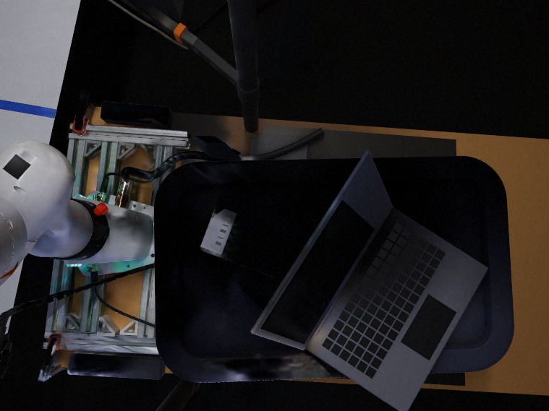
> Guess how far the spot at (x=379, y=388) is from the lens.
About 750mm.
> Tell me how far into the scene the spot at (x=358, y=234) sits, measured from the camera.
About 718mm.
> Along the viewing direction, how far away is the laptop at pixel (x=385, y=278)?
About 776mm.
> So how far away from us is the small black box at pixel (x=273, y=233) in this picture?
About 745mm.
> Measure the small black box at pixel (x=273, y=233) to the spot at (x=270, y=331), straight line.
About 185mm.
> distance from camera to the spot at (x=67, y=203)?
About 653mm.
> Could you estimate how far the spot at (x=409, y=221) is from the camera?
About 791mm.
